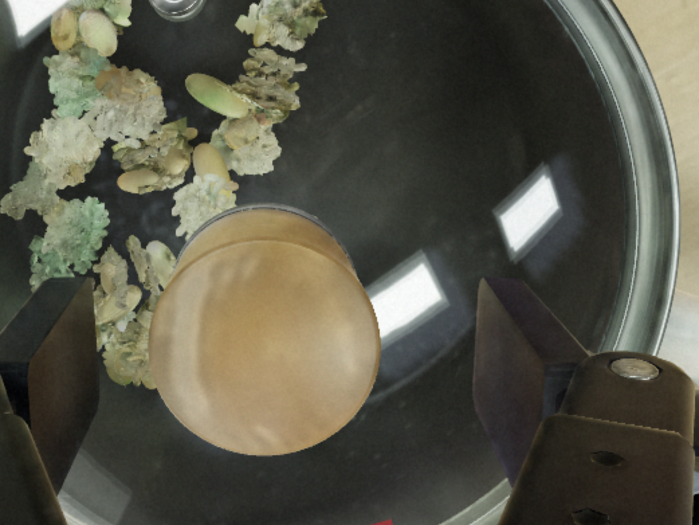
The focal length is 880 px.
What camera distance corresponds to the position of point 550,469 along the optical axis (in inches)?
2.59

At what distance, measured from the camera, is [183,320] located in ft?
0.438

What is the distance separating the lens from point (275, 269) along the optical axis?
0.435 ft

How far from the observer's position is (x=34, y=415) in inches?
4.00

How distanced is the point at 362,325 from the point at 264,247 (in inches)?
0.76

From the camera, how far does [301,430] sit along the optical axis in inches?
5.50

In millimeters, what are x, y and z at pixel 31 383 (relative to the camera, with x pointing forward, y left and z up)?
(100, 37, -14)

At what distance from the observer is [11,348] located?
103 mm

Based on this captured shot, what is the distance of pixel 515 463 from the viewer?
0.384ft

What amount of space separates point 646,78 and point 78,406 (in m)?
0.122

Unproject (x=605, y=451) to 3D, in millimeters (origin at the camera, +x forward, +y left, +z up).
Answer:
(68, -19, -14)

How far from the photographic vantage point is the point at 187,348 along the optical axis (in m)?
0.134

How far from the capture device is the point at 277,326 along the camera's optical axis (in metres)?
0.134

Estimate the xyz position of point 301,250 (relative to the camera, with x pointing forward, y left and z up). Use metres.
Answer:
(0.133, 0.007, 0.002)
